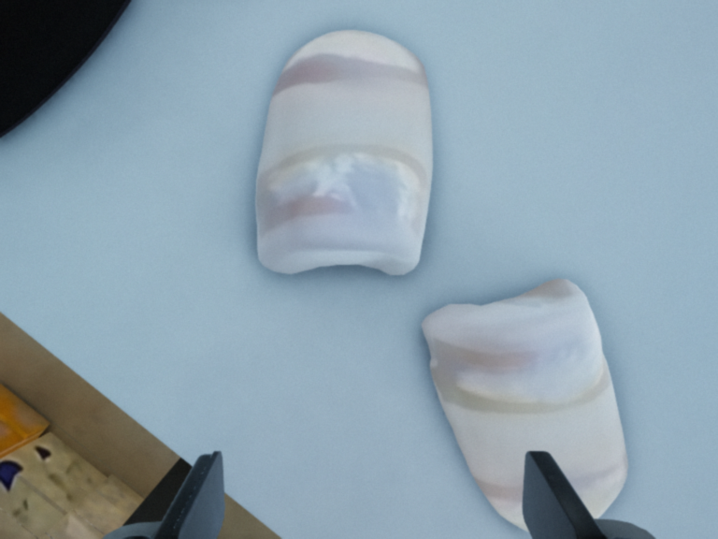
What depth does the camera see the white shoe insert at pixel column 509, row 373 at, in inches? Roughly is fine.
That's 8 inches.
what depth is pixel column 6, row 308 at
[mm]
Around 230 millimetres.
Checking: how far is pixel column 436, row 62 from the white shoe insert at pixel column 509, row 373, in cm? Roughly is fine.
Close to 14 centimetres.
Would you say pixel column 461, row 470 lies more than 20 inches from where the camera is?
no
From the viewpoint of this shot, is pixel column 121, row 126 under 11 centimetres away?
no
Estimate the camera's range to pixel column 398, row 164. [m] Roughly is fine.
Close to 0.22 metres.
